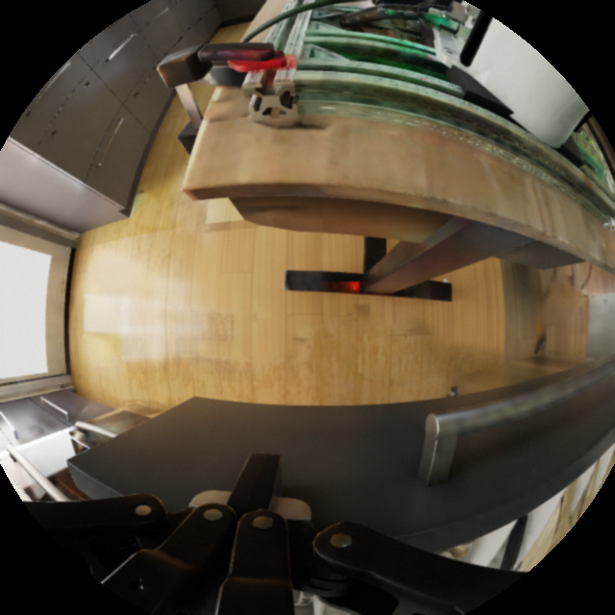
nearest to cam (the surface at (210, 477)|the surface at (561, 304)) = The surface at (210, 477)
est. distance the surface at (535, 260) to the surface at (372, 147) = 0.360 m
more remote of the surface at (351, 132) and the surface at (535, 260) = The surface at (535, 260)
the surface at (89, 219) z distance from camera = 0.878 m
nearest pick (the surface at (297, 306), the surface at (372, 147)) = The surface at (372, 147)
